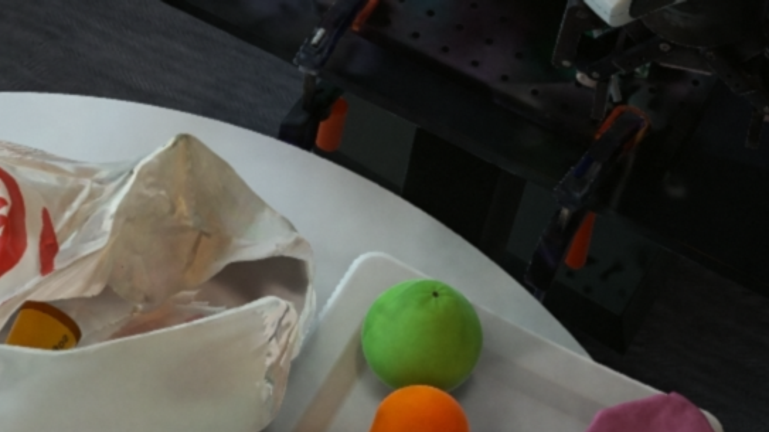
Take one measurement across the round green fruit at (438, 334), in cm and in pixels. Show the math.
Physical span ≈ 7.8 cm
Opposite edges: (361, 333), (482, 336)
Apparent span = √((482 - 361)² + (336 - 333)²) = 121 px
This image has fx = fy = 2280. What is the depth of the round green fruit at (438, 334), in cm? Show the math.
Depth = focal length · physical span / apparent span = 2280 · 7.8 / 121 = 147.0 cm
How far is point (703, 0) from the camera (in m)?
1.215
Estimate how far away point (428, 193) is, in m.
1.952
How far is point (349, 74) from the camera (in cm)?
173.0
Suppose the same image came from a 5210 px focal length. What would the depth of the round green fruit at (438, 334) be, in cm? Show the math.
Depth = focal length · physical span / apparent span = 5210 · 7.8 / 121 = 335.9 cm
